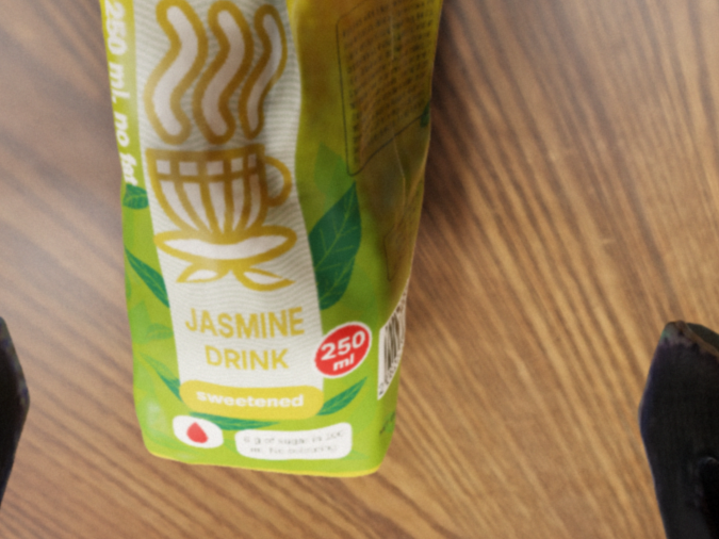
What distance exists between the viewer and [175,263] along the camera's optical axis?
0.348 ft

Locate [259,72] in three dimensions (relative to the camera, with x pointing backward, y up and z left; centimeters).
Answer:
(-9.4, 2.8, 1.4)

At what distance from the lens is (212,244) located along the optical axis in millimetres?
102

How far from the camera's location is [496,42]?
0.131 meters

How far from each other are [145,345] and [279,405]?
0.027m

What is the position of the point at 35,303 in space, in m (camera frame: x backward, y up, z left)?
(-0.171, -0.008, 0.082)

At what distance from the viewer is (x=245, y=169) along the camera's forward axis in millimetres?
100

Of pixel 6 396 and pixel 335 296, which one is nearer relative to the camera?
pixel 6 396

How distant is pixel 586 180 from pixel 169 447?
4.24 inches

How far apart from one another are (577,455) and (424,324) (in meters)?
0.072

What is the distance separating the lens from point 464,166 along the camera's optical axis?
5.82 inches

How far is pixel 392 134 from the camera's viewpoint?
12.3 cm

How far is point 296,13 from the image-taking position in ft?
0.289

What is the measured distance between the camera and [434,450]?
204 mm

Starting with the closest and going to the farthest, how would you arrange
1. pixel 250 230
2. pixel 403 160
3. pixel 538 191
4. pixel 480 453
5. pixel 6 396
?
1. pixel 6 396
2. pixel 250 230
3. pixel 403 160
4. pixel 538 191
5. pixel 480 453

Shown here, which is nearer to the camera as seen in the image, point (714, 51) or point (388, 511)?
point (714, 51)
